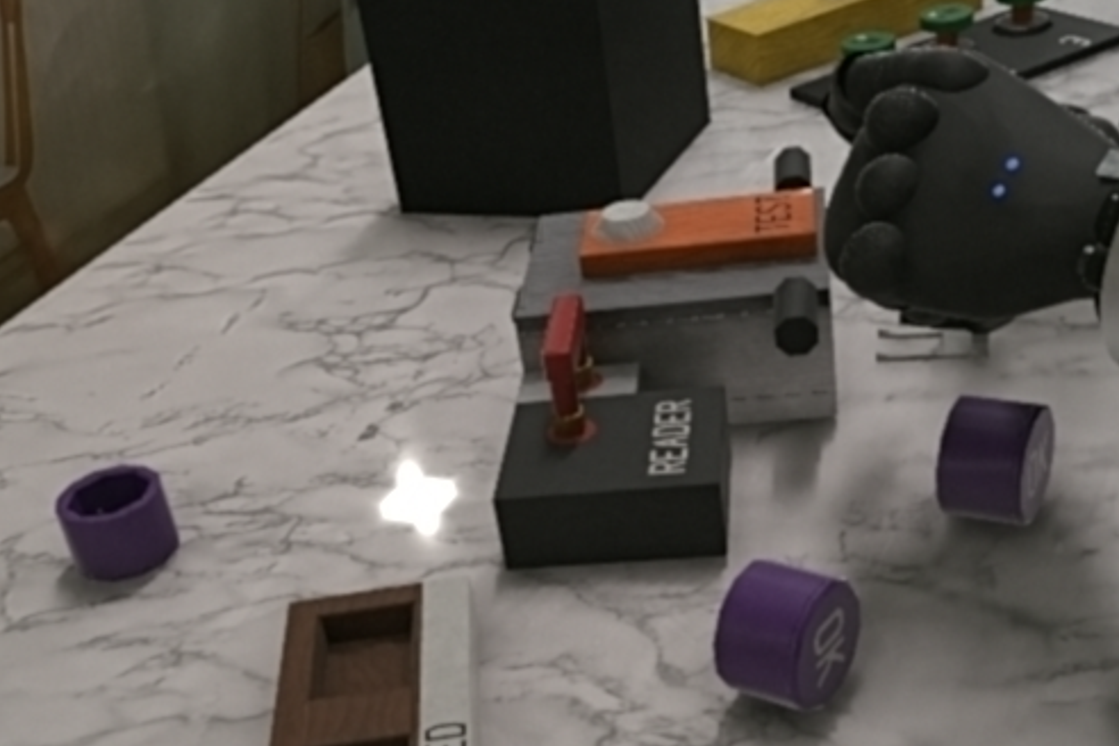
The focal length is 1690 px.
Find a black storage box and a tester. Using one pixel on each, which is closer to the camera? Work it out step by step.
Black storage box: pixel (553, 85), depth ≈ 88.7 cm
Tester: pixel (665, 305), depth ≈ 69.2 cm
Comparison: 69.2 < 88.7
Closer: tester
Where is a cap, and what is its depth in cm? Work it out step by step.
Location: (96, 528)
Edges: (66, 541), (170, 506)
Span in the image = √((170 − 66)² + (541 − 506)²) = 110 px
Physical span ≈ 4.4 cm
Distance from the camera = focal length × physical span ÷ span in the image = 1690 × 4.4 ÷ 110 = 67.6 cm
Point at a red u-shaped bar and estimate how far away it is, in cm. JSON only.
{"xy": [569, 371], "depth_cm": 65.0}
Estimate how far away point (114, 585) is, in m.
0.699
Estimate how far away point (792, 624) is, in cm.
53.7
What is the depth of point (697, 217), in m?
0.726
